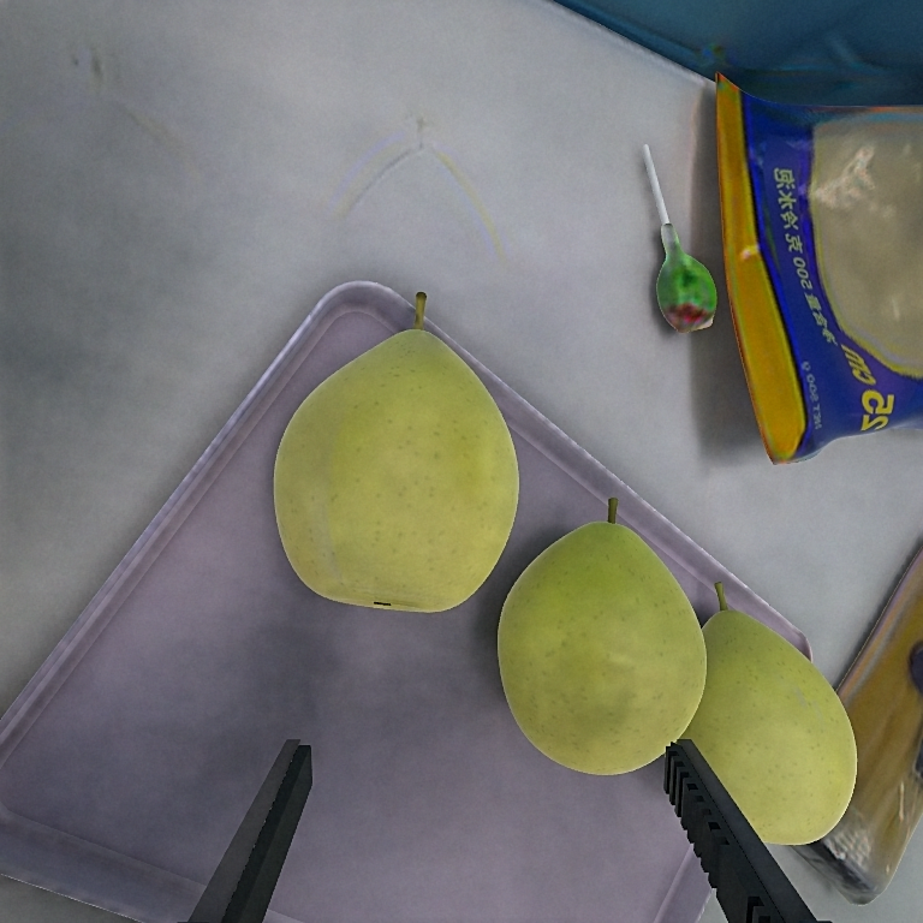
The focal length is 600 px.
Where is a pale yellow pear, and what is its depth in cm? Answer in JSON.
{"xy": [426, 454], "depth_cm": 15.4}
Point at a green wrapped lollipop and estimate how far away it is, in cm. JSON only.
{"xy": [676, 297], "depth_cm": 26.1}
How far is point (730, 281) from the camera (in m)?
0.259
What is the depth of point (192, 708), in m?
0.203
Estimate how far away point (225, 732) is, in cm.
20.8
